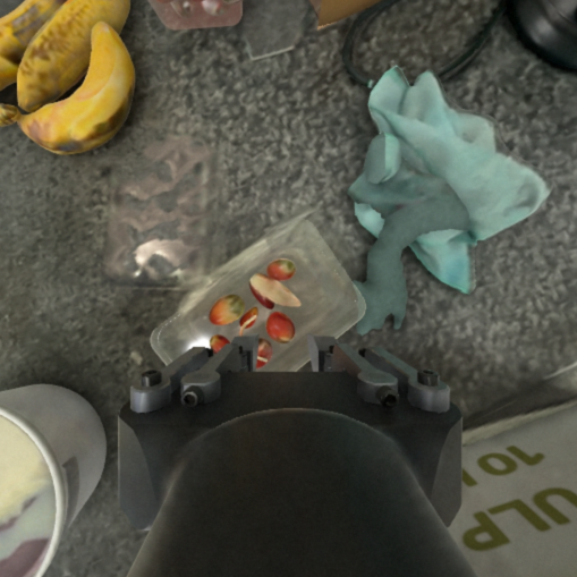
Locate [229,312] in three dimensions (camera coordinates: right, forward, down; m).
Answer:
(-0.047, 0.207, 0.017)

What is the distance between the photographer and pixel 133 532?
9.09 inches

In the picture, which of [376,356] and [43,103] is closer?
[376,356]

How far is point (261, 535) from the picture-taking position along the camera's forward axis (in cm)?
2.7

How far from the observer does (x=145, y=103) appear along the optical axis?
0.227 metres

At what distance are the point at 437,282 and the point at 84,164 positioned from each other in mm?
332

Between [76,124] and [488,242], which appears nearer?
[76,124]

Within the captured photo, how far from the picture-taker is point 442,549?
1.19 inches

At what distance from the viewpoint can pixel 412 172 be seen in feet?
0.681

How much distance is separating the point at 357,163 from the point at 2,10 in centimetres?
36.1

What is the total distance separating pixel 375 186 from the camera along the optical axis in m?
0.207

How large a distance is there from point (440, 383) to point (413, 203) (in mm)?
169

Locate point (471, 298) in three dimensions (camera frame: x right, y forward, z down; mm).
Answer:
(159, 237, 7)

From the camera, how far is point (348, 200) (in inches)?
9.18

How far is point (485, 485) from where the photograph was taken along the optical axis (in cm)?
19.8

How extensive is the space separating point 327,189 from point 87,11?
0.238 metres

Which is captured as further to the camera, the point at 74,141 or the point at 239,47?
the point at 239,47
